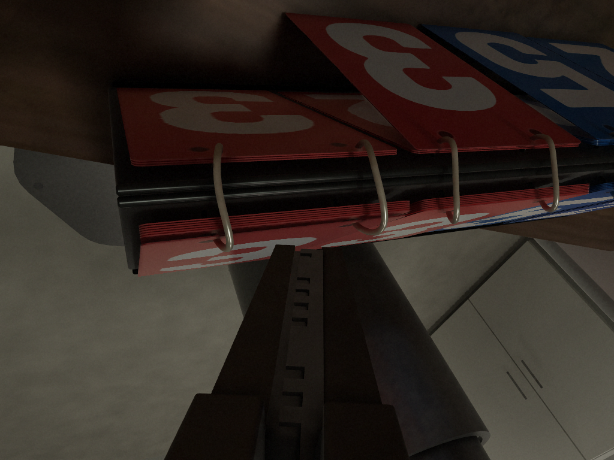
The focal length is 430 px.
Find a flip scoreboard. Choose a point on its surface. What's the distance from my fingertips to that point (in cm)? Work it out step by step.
Where the fingertips would meet: at (307, 277), depth ≈ 8.1 cm
Flip scoreboard: at (482, 144), depth ≈ 15.5 cm
Forward = object depth − fingertip depth = 15.5 − 8.1 = 7.4 cm
Right of the fingertips ≈ 6.3 cm
Down from the fingertips ≈ -4.0 cm
Straight-line distance = √(forward² + right² + down²) = √(7.4² + 6.3² + (-4.0)²) = 10.5 cm
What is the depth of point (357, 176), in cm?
13.1
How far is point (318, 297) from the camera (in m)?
0.06
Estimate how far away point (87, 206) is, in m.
0.72
